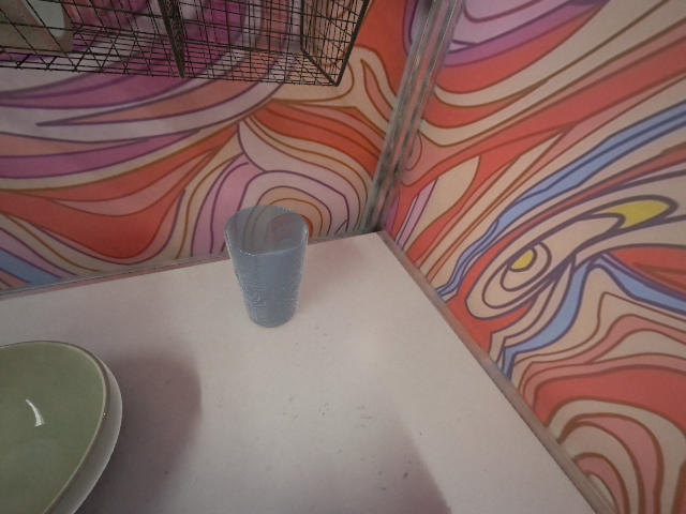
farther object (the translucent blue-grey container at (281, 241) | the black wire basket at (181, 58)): translucent blue-grey container
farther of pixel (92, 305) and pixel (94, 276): pixel (94, 276)
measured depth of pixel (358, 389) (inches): 11.5
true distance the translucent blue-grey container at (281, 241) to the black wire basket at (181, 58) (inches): 7.3
